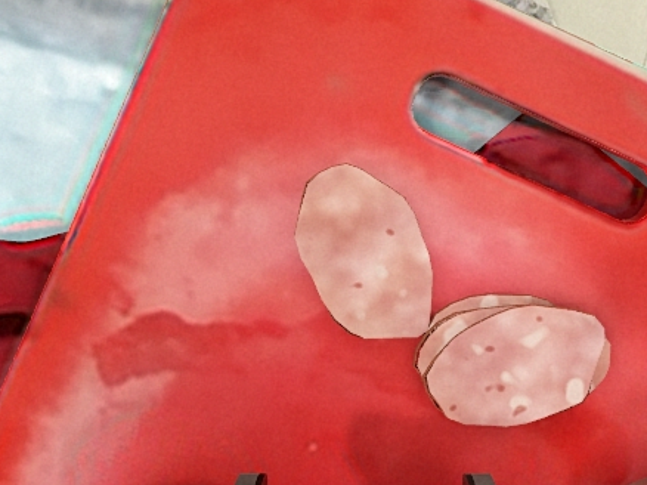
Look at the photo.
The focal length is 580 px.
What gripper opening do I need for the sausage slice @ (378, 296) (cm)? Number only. 3.9
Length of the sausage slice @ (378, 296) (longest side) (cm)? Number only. 6.1
